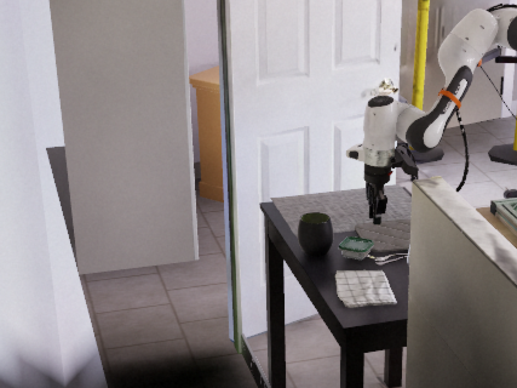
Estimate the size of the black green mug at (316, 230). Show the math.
Actual size ≈ 13.7 cm
Opposite edges: (316, 212), (316, 257)
Apparent size = 257 - 212 = 45 px
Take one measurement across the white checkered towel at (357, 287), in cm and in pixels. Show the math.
Actual size ≈ 14.9 cm
Opposite edges: (336, 289), (389, 285)
Apparent size = sqrt((389 - 336)^2 + (289 - 285)^2) = 53 px
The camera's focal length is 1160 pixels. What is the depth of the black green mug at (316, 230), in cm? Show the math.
Depth = focal length * actual size / apparent size = 1160 * 13.7 / 45 = 353.2 cm
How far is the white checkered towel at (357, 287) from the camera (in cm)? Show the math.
Depth = focal length * actual size / apparent size = 1160 * 14.9 / 53 = 326.1 cm
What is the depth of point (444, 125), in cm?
308.9
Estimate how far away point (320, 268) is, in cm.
329.2
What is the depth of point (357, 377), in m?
3.071
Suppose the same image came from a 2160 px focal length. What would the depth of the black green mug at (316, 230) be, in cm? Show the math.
Depth = focal length * actual size / apparent size = 2160 * 13.7 / 45 = 657.6 cm
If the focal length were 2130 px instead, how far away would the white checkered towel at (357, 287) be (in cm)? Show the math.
Depth = focal length * actual size / apparent size = 2130 * 14.9 / 53 = 598.8 cm
